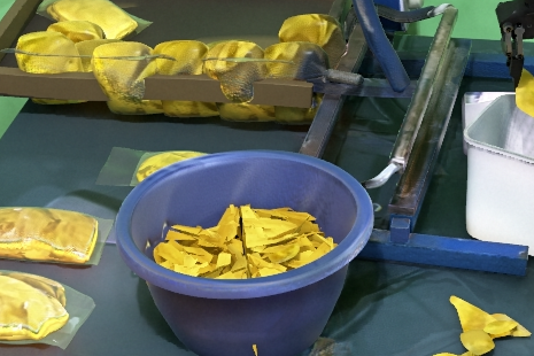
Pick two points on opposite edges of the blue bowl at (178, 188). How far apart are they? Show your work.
True size ≈ 25.2 cm
Opposite edges: (130, 191), (338, 296)
Size in the image = √((338 − 130)² + (296 − 191)²) = 233 px
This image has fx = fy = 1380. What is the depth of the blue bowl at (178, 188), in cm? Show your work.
Depth = focal length × true size / size in the image = 1380 × 25.2 / 233 = 149.3 cm
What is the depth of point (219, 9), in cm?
205.8
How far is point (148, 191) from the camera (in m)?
1.493
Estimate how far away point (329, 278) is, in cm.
138.6
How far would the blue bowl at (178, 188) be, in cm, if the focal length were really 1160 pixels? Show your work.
Depth = focal length × true size / size in the image = 1160 × 25.2 / 233 = 125.5 cm
